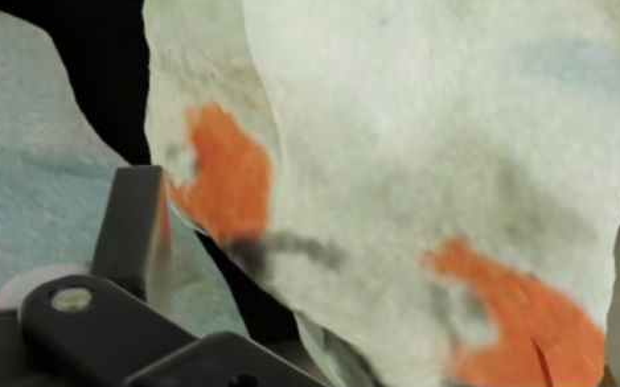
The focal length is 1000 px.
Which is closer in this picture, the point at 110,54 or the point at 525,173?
the point at 525,173

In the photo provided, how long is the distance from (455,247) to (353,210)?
0.019m

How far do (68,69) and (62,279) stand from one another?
0.130 m

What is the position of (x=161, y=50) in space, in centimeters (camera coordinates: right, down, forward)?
(-2.6, -2.5, 17.2)

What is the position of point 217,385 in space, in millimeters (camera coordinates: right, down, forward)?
(-8, 18, 91)

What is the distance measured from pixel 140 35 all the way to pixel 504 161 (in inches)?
3.76

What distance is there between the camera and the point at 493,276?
0.171 metres

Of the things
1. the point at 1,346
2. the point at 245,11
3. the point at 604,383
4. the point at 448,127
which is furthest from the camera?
the point at 604,383

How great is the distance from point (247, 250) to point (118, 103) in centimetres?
9.1

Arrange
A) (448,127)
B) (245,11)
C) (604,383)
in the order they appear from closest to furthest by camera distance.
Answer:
(245,11), (448,127), (604,383)

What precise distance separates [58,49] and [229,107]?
0.081 metres

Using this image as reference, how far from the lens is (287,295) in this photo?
16.0cm

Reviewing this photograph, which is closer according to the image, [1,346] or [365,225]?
[1,346]

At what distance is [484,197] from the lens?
178 millimetres

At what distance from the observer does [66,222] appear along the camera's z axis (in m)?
0.239

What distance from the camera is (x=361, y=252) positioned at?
16.5cm

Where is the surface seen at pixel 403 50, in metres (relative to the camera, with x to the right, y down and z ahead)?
(0.016, -0.025, 0.174)

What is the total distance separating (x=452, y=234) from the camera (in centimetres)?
17.3

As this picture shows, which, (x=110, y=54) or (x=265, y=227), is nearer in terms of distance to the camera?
(x=265, y=227)

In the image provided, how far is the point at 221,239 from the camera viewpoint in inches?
6.56

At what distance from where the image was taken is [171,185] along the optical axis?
182mm

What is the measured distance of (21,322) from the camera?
11.0cm

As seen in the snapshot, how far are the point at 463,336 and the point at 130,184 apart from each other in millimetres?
59
